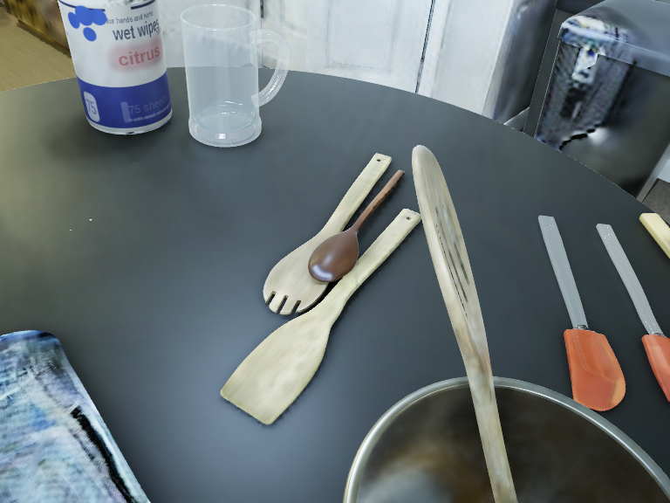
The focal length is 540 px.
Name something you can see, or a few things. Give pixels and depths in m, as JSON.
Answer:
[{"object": "red orange spatula", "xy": [659, 345], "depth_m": 0.482}, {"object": "dark brown wooden spoon", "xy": [322, 265], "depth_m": 0.512}, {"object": "brown wooden slotted spoon", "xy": [447, 228], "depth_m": 0.231}, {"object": "white blue container", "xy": [129, 64], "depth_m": 0.638}, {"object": "light wooden spatula", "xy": [260, 379], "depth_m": 0.427}, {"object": "wooden fork", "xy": [300, 280], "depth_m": 0.514}]

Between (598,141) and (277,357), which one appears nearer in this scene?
(277,357)

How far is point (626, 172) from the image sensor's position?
1546 mm

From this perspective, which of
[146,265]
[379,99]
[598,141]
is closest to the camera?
[146,265]

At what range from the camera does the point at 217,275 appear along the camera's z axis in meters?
0.517

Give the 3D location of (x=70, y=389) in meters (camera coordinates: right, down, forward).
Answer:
(-0.197, 0.103, 0.400)

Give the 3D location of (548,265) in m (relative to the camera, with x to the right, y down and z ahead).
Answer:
(0.224, 0.015, 0.566)

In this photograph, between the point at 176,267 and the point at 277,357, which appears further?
the point at 176,267

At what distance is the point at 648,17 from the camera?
148.4 centimetres

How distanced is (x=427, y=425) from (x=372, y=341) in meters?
0.204

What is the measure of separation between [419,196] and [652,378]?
385mm

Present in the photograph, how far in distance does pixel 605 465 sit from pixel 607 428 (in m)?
0.021

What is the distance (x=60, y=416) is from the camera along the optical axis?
0.379 m

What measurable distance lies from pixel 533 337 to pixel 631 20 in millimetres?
1343

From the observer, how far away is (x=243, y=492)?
0.364 metres

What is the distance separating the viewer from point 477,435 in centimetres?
28.2

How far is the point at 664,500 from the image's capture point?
22.3cm

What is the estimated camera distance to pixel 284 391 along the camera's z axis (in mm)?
420
